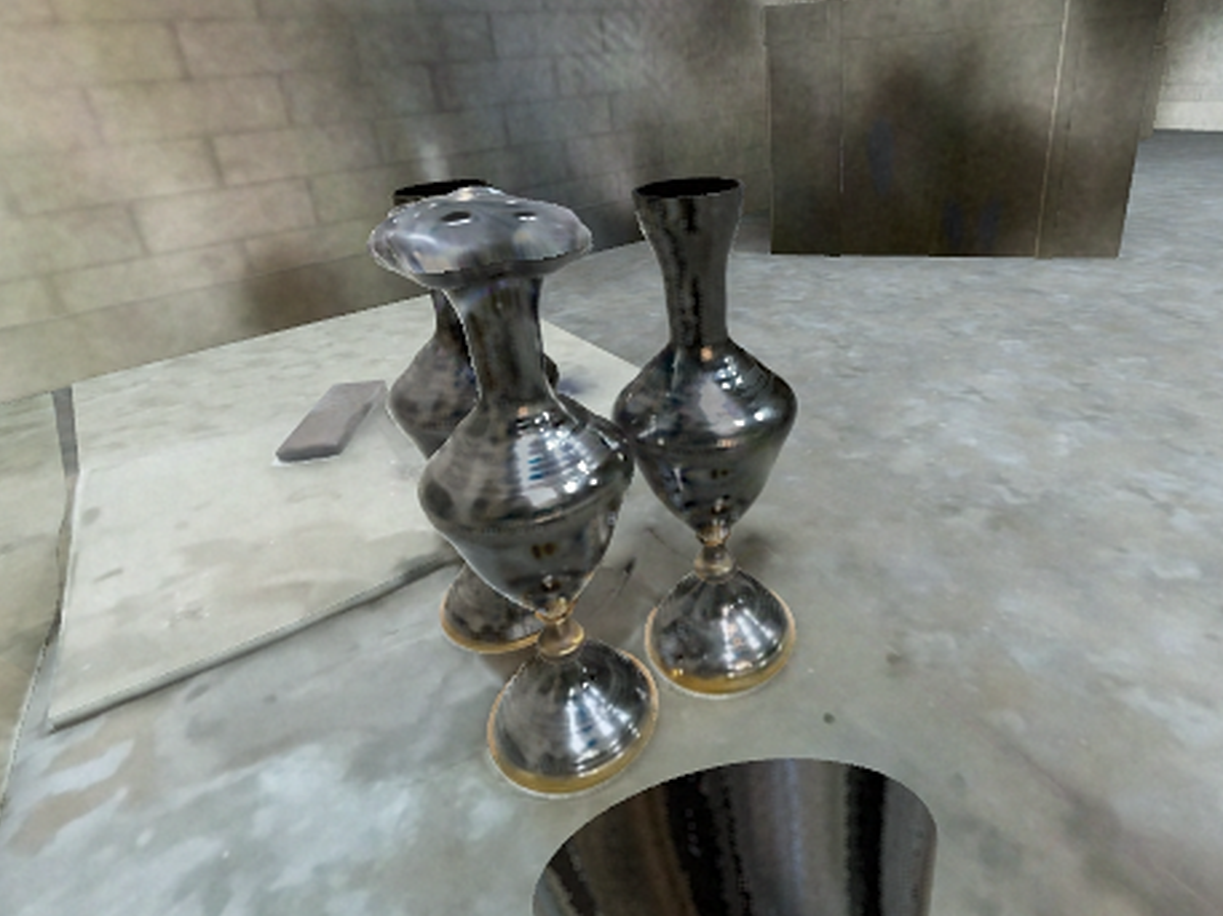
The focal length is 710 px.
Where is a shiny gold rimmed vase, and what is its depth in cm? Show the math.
Pixel: (531, 462)
Edges: (423, 510), (634, 467)
Apparent size = √((634 - 423)² + (510 - 467)²) = 215 px
True size ≈ 10.3 cm
Distance = focal length · true size / apparent size = 710 · 10.3 / 215 = 34.0 cm
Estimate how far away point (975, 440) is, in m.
0.724
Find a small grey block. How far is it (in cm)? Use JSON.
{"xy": [351, 413], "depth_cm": 81.1}
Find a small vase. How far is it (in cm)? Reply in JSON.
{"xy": [742, 419], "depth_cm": 38.3}
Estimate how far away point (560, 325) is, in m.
1.125
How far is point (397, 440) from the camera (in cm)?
78.3
